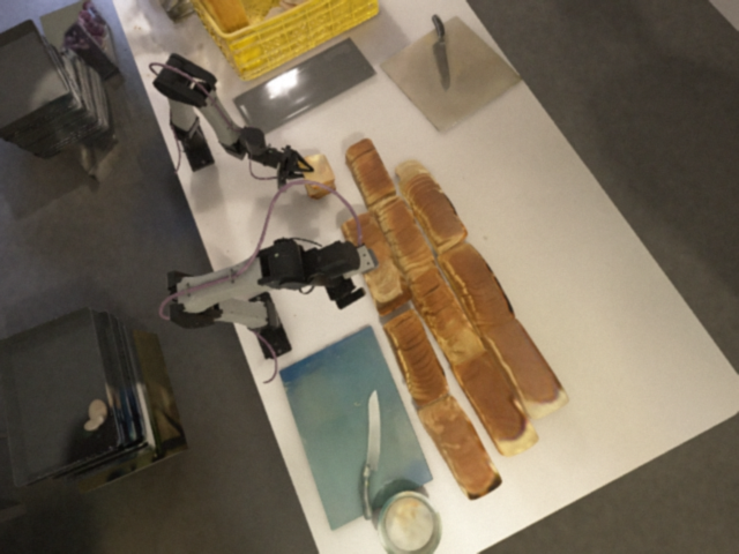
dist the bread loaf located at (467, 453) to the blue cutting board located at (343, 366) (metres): 0.40
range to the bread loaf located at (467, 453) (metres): 1.00
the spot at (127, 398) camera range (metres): 1.60
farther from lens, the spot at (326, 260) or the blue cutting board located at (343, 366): blue cutting board located at (343, 366)
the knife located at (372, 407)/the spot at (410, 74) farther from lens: spot at (410, 74)
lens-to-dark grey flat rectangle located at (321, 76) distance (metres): 1.42
